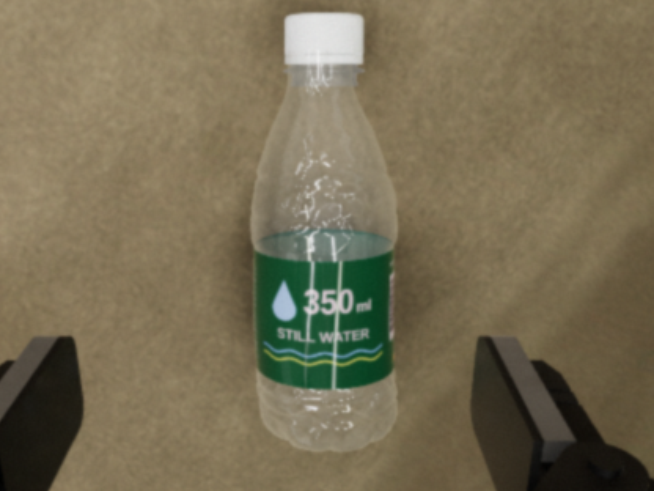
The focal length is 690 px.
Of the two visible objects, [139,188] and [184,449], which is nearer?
[139,188]

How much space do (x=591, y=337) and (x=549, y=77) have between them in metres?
0.131

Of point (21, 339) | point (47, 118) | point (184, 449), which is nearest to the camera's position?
point (47, 118)

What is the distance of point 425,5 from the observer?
0.980 ft

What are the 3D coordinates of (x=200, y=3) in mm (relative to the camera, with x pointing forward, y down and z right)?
(284, -100, -52)

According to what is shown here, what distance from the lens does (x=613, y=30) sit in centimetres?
31.5

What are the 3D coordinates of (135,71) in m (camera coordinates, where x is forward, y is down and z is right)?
(0.286, -0.073, -0.080)

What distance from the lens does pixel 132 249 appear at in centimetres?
30.4

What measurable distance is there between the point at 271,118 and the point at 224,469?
6.75 inches

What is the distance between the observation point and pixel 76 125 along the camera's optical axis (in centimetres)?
28.8

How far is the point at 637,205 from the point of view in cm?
33.7

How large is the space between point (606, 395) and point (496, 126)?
15.5 centimetres

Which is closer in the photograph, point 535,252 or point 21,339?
point 21,339

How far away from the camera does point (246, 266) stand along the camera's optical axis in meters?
0.314

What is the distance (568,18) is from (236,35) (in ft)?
0.483

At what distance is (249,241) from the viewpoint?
0.311 m

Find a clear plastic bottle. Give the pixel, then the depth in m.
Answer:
[308,262], 0.259 m

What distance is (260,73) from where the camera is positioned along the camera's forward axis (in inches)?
11.60
